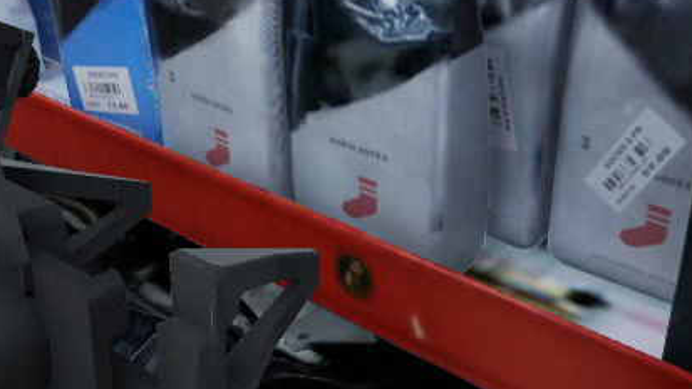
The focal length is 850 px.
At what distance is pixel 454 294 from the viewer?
367mm

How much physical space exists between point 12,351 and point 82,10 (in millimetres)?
296

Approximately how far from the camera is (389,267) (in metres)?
0.388

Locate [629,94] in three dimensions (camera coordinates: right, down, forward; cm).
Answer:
(12.2, -4.3, 36.4)

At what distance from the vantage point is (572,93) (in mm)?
381

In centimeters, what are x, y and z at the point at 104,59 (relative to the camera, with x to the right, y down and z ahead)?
(-14.3, -8.0, 50.9)

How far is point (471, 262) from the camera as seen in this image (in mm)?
425

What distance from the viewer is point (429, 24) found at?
1.121 ft

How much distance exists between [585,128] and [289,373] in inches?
16.65

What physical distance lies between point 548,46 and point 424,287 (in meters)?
0.123

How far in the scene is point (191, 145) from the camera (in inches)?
18.81

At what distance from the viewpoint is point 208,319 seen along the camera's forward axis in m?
0.258

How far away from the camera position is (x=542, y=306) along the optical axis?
1.316 feet

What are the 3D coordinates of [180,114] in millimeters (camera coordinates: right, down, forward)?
(-92, -44, 474)

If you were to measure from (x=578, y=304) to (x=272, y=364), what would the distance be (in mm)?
392

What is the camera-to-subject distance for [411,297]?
0.386 metres
